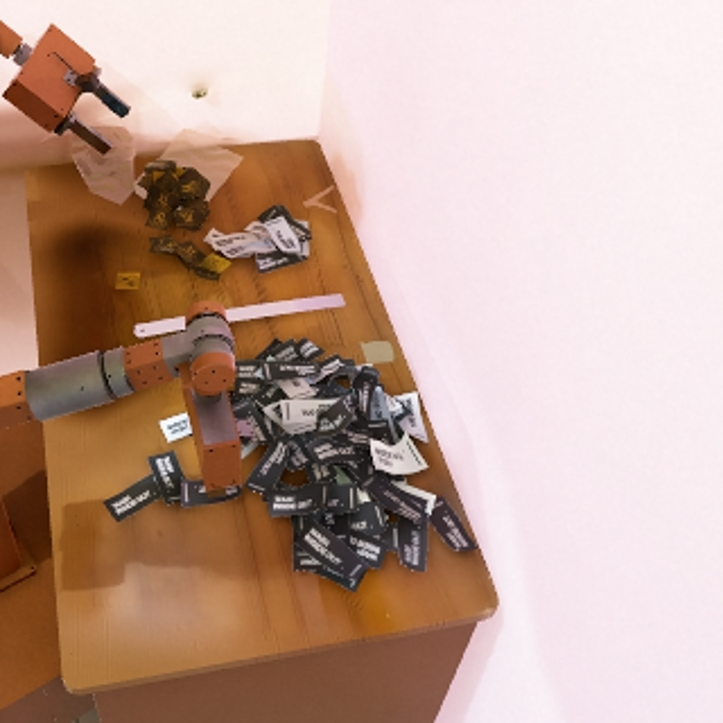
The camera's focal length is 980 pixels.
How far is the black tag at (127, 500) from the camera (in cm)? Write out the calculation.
Physical size ≈ 7.5 cm
Endpoints: (109, 512), (157, 484)
Size in the image = √((157 − 109)² + (512 − 484)²) = 56 px
Distance from the camera = focal length × physical size / size in the image = 980 × 7.5 / 56 = 131.2 cm
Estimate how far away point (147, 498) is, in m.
1.312
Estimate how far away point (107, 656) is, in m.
1.170
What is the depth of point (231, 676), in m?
1.269
